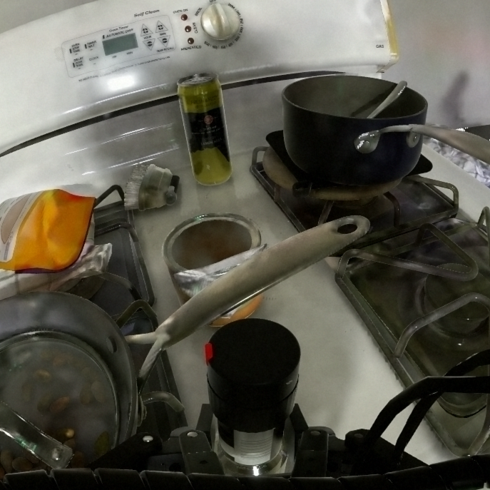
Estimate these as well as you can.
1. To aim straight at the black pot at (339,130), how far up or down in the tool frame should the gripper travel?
207 mm up.
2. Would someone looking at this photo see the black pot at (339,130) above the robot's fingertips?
Yes.
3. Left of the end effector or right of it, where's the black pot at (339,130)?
For the black pot at (339,130), it's right.
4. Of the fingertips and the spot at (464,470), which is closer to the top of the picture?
The fingertips are closer to the top edge than the spot at (464,470).
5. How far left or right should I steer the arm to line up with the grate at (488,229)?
Estimate: 255 mm to the right.
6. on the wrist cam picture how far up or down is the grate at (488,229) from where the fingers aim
Approximately 119 mm up.
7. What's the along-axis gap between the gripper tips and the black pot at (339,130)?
About 143 mm, forward only.
